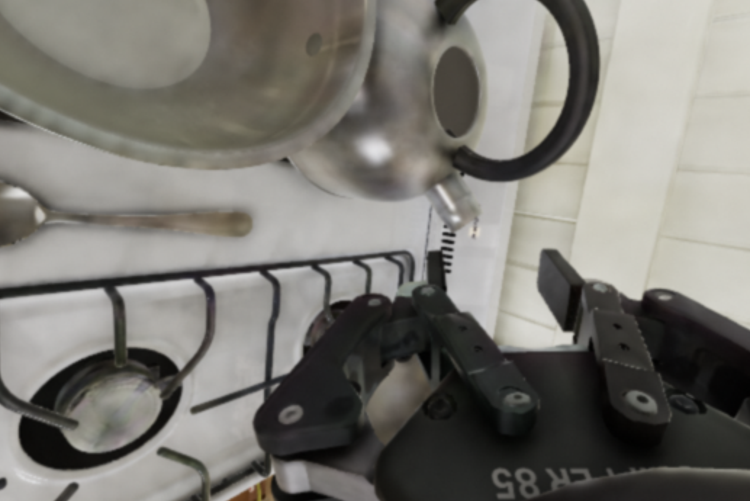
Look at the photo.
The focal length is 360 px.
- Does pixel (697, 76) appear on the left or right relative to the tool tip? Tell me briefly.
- To center on pixel (697, 76), the arm must translate right.
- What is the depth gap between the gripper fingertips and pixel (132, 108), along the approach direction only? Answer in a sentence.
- Only counting the approach direction, pixel (132, 108) is forward of the fingertip plane by 0.075 m.
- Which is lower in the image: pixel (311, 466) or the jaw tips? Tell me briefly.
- Pixel (311, 466) is lower in the image.
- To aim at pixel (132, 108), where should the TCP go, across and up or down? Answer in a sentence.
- Aligning the claw with pixel (132, 108) in the gripper's own frame takes 0.207 m left and 0.071 m up.
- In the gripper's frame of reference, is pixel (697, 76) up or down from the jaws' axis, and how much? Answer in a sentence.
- Relative to where the jaws point in the wrist view, pixel (697, 76) is 0.101 m up.
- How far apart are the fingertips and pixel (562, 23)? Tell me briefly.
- Measured from the fingertips, pixel (562, 23) is 0.155 m away.
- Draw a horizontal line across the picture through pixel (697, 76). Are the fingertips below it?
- Yes.
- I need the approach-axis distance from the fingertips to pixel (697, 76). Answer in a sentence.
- The approach depth from the fingertips to pixel (697, 76) is about 0.293 m.
